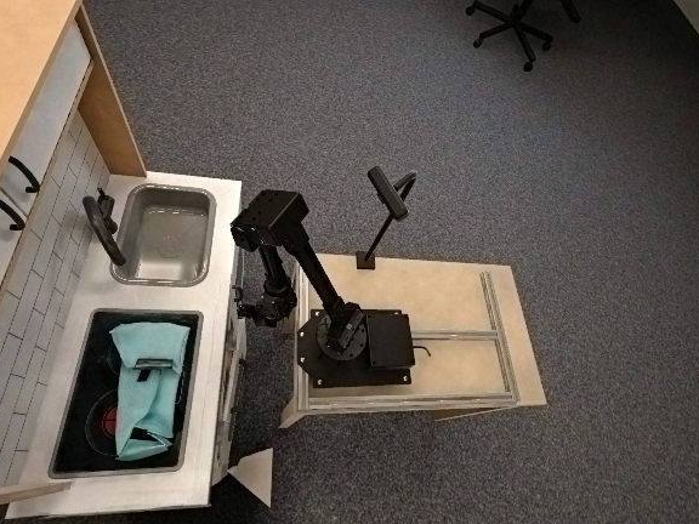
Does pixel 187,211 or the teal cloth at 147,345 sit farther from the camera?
pixel 187,211
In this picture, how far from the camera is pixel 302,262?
0.52 meters
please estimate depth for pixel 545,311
1.59 meters
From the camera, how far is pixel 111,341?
0.68 meters
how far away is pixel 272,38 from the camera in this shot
1.98 meters
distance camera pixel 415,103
2.01 meters
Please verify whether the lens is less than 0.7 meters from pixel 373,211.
no
